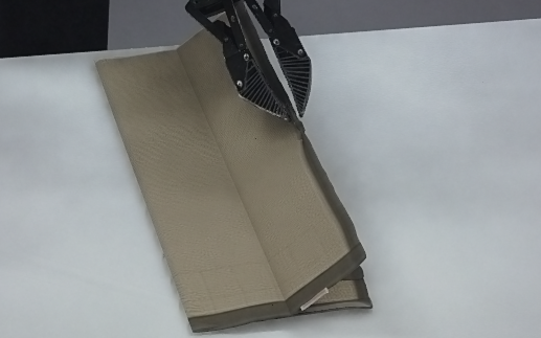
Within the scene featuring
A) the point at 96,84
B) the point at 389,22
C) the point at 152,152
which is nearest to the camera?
the point at 152,152

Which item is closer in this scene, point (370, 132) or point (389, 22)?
point (370, 132)

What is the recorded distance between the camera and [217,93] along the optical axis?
1.525m

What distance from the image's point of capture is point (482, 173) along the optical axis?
1.513 metres

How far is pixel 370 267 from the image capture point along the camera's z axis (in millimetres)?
1382

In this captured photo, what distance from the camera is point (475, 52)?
1.687 metres

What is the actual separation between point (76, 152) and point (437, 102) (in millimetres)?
380

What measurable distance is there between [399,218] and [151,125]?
0.256 metres

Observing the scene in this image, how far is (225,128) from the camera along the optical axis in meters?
1.488

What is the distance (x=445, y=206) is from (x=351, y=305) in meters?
0.182

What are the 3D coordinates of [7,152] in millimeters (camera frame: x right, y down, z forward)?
(-246, -16, 1463)

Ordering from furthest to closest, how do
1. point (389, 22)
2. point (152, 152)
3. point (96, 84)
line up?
point (389, 22) > point (96, 84) > point (152, 152)

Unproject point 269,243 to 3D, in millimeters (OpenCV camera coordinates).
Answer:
(-1, 65, 1367)

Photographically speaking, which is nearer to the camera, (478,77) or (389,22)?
(478,77)

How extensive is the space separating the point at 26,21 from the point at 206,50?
53.2 cm

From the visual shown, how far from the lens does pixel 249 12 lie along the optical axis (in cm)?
320.2

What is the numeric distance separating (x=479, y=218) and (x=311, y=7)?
1828mm

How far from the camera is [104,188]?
1.433 m

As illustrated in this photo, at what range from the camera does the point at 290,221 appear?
136.6cm

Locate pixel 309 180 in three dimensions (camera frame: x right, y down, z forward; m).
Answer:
(0.034, 0.010, 1.380)

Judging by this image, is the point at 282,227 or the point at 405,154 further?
the point at 405,154

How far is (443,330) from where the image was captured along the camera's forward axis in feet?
4.350

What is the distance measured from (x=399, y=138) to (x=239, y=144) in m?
0.177
